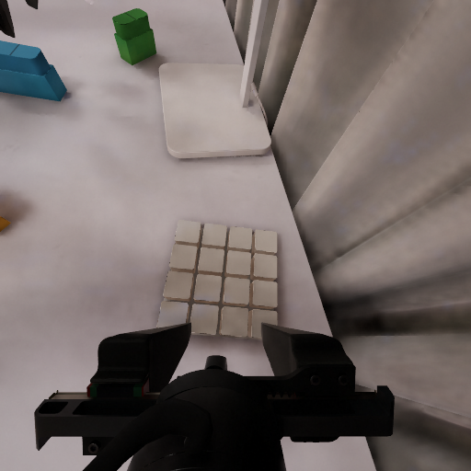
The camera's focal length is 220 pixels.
The true width of the green block @ column 130, row 36 is 2.6 inches.
distance from the blue block @ column 28, row 74 to the green block @ column 130, row 36 is roughly 6.7 inches
The range from the camera to the blue block @ column 28, row 74 is 12.3 inches.
In camera coordinates, the green block @ column 130, row 36 has a depth of 14.6 inches.
